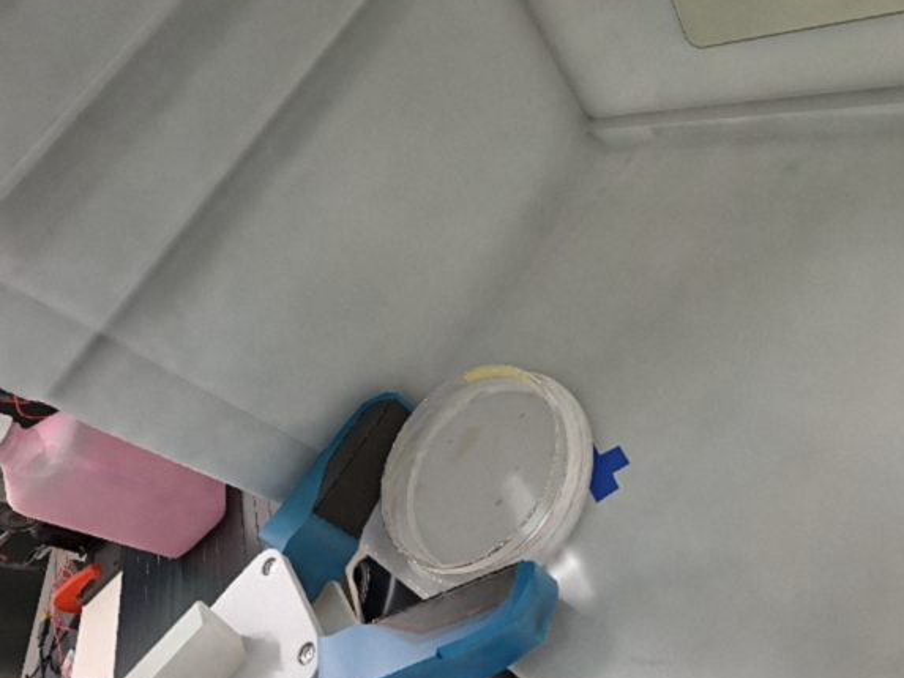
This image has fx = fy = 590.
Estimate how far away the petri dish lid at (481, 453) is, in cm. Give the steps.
Real span ≈ 9.0 cm
Endpoints: (424, 569), (523, 371)
Span in pixels = √((523 − 424)² + (569 − 371)²) = 221 px
Distance from the camera = focal length × real span / span in pixels = 590 × 9.0 / 221 = 24.0 cm
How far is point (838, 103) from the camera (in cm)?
25.6
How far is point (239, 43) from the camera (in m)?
0.218
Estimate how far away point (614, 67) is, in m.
0.311
